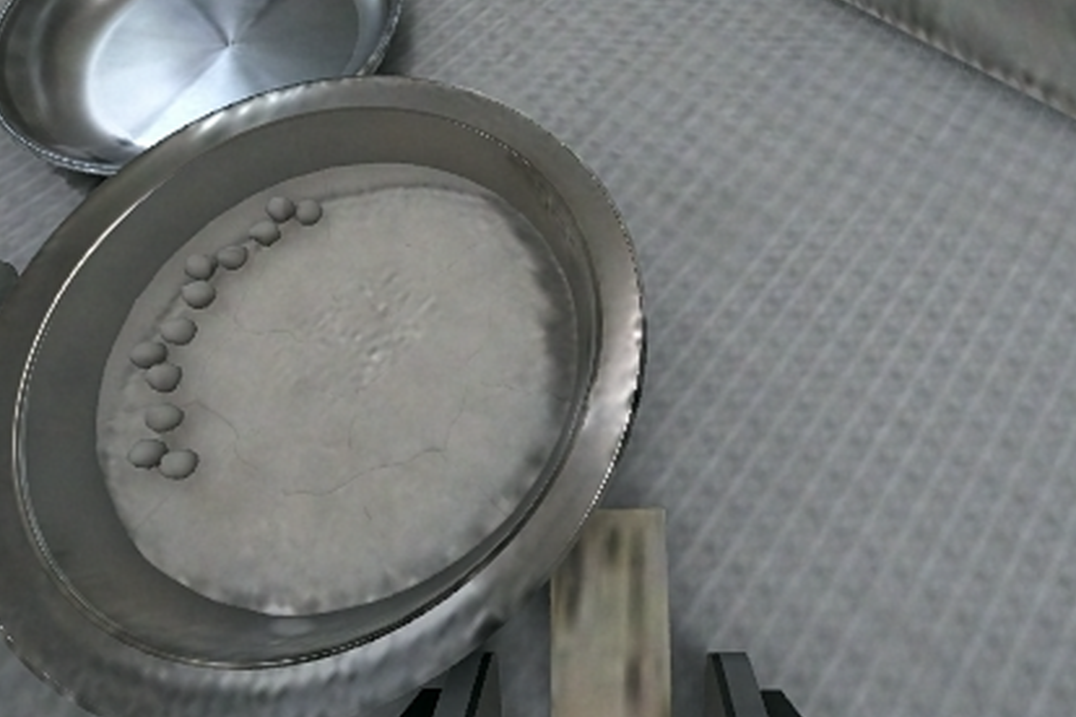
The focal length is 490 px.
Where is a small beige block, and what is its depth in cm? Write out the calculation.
Location: (604, 668)
Opposite edges: (551, 628), (670, 626)
Span in pixels = sqrt((670 - 551)**2 + (628 - 626)**2) = 119 px
Real span ~ 2.4 cm
Depth = focal length * real span / span in pixels = 490 * 2.4 / 119 = 9.9 cm
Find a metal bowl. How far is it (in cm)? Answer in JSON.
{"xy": [204, 687], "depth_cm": 8.0}
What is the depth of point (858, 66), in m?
0.177
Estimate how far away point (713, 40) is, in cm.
18.2
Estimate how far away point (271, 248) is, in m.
0.124
